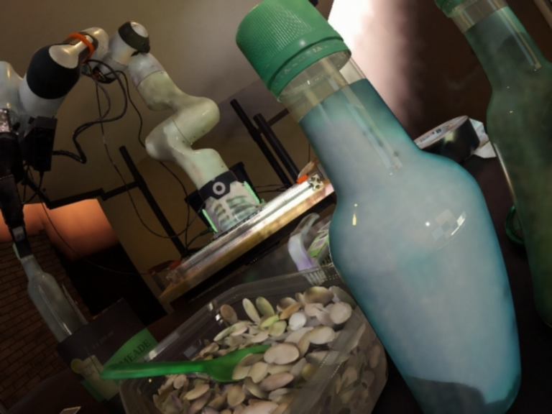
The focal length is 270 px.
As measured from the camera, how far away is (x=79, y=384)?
1.329 ft

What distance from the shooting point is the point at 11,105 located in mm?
257

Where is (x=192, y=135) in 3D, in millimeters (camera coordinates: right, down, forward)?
(-244, -208, 739)

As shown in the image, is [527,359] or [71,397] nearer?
[527,359]

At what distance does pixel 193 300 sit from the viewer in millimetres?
609

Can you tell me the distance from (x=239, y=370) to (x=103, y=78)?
74.7cm

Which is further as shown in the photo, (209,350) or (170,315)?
(170,315)

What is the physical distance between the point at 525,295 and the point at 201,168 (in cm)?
72.9

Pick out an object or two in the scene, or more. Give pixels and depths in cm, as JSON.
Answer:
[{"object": "seed", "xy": [318, 336], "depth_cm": 11.7}, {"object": "green spoon", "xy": [219, 366], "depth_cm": 14.8}, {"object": "bottle", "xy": [402, 255], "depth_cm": 5.0}]

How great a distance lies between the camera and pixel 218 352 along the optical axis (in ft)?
0.62

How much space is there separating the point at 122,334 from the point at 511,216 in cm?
40.0

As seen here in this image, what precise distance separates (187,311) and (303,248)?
0.38m

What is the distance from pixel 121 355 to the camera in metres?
0.24

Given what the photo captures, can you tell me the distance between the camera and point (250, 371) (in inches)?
4.52

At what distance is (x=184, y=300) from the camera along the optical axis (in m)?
0.73

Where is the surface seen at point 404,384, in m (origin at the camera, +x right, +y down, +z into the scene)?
(0.068, 0.094, 0.110)

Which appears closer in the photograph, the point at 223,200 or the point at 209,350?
the point at 209,350

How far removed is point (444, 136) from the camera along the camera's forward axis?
342 millimetres
